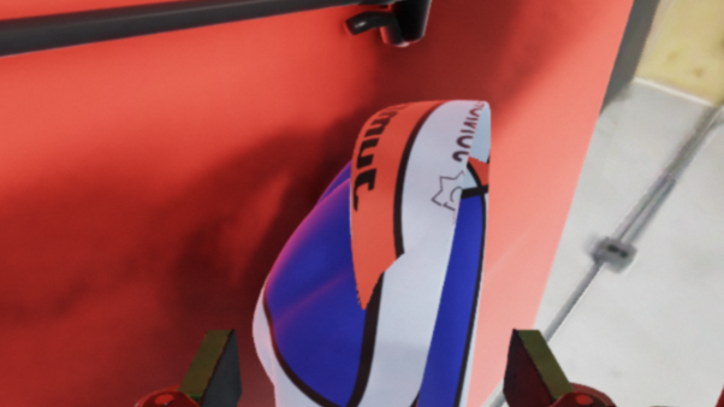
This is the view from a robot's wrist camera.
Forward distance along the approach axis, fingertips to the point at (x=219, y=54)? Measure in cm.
0.7 cm.
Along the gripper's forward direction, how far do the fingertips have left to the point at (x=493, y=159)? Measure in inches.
8.3 in.
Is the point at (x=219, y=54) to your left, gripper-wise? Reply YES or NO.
YES.
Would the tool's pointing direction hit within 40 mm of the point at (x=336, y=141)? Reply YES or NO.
NO.
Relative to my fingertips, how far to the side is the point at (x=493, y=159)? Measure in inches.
3.2 in right.
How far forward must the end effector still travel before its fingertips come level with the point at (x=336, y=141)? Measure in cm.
6.6 cm.
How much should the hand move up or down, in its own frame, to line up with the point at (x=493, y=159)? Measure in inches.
0.9 in up.
